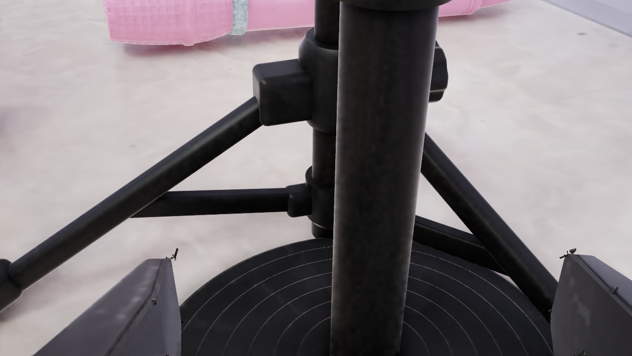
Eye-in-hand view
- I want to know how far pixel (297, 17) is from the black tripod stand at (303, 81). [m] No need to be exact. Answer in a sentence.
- Taking depth into account, pixel (297, 17) and the black tripod stand at (303, 81) are 0.19 metres apart.
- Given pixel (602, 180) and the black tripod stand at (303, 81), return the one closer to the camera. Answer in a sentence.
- In the depth comparison of pixel (602, 180) and the black tripod stand at (303, 81), the closer one is the black tripod stand at (303, 81).
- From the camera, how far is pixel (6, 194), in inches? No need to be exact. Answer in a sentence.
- Pixel (6, 194) is at a depth of 9 inches.
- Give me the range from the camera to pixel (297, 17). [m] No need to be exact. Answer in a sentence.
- From the lens, pixel (297, 17) is about 0.35 metres away.
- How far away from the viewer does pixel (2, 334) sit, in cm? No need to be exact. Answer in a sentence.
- The range from the camera to pixel (2, 334) is 18 centimetres.
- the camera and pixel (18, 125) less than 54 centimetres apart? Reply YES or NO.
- YES
